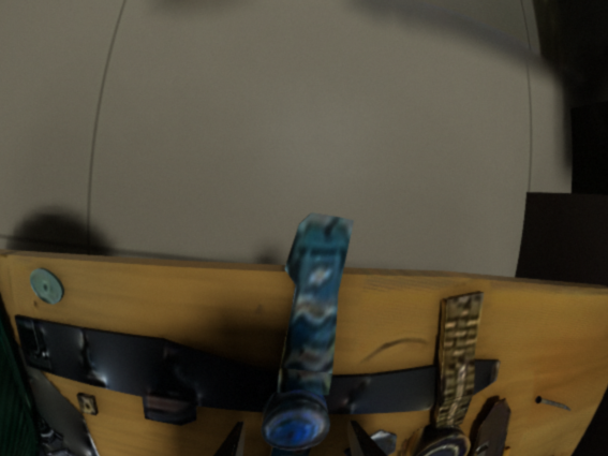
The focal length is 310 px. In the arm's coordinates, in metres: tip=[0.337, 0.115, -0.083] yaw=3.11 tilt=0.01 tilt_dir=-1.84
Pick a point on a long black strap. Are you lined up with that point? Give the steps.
Long black strap: at (218, 380)
Going straight down, the gripper lands at: (295, 411)
Error right in the picture ≈ -0.032 m
Error up in the picture ≈ 0.015 m
Picture right, in the arm's axes = (cos(yaw), sin(yaw)) = (cos(3.11), sin(3.11)) = (-1.000, 0.032)
Picture up, in the arm's axes = (-sin(yaw), cos(yaw)) = (-0.032, -1.000)
Move = error right × picture right + error up × picture up = -0.032 × (-1.000, 0.032) + 0.015 × (-0.032, -1.000) = (0.032, -0.016) m
New position = tip + move = (0.337, 0.115) + (0.032, -0.016) = (0.369, 0.099) m
Length of the move = √(0.032² + (-0.016)²) = 0.036 m
Lined up (within 0.02 m)? 0.036 ≥ 0.02, so no
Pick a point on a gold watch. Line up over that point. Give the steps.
Gold watch: at (459, 325)
Going straight down, the gripper lands at: (295, 411)
Error right in the picture ≈ 0.069 m
Error up in the picture ≈ 0.038 m
Picture right, in the arm's axes = (cos(yaw), sin(yaw)) = (cos(3.11), sin(3.11)) = (-1.000, 0.032)
Picture up, in the arm's axes = (-sin(yaw), cos(yaw)) = (-0.032, -1.000)
Move = error right × picture right + error up × picture up = 0.069 × (-1.000, 0.032) + 0.038 × (-0.032, -1.000) = (-0.070, -0.036) m
New position = tip + move = (0.337, 0.115) + (-0.070, -0.036) = (0.267, 0.079) m
Length of the move = √((-0.070)² + (-0.036)²) = 0.079 m
Lined up before the move (within 0.02 m)? 0.079 ≥ 0.02, so no
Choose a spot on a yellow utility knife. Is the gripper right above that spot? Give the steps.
Yellow utility knife: at (490, 431)
Going straight down, the gripper lands at: (295, 411)
Error right in the picture ≈ 0.109 m
Error up in the picture ≈ -0.031 m
Picture right, in the arm's axes = (cos(yaw), sin(yaw)) = (cos(3.11), sin(3.11)) = (-1.000, 0.032)
Picture up, in the arm's axes = (-sin(yaw), cos(yaw)) = (-0.032, -1.000)
Move = error right × picture right + error up × picture up = 0.109 × (-1.000, 0.032) + (-0.031) × (-0.032, -1.000) = (-0.108, 0.034) m
New position = tip + move = (0.337, 0.115) + (-0.108, 0.034) = (0.229, 0.149) m
Length of the move = √((-0.108)² + 0.034²) = 0.113 m
Lined up (within 0.02 m)? 0.113 ≥ 0.02, so no
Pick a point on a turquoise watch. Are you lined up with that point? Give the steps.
Turquoise watch: at (323, 267)
Going straight down, the gripper lands at: (295, 411)
Error right in the picture ≈ 0.009 m
Error up in the picture ≈ 0.063 m
Picture right, in the arm's axes = (cos(yaw), sin(yaw)) = (cos(3.11), sin(3.11)) = (-1.000, 0.032)
Picture up, in the arm's axes = (-sin(yaw), cos(yaw)) = (-0.032, -1.000)
Move = error right × picture right + error up × picture up = 0.009 × (-1.000, 0.032) + 0.063 × (-0.032, -1.000) = (-0.011, -0.063) m
New position = tip + move = (0.337, 0.115) + (-0.011, -0.063) = (0.326, 0.052) m
Length of the move = √((-0.011)² + (-0.063)²) = 0.064 m
Lined up (within 0.02 m)? 0.064 ≥ 0.02, so no
